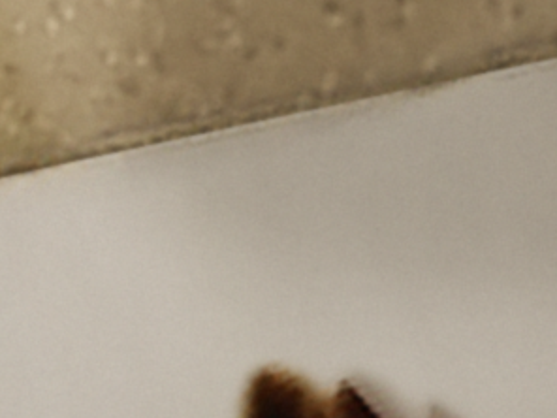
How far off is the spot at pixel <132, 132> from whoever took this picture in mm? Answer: 203
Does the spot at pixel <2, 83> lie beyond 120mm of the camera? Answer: Yes
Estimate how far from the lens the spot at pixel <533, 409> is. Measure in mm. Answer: 196
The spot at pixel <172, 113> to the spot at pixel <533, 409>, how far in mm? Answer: 67
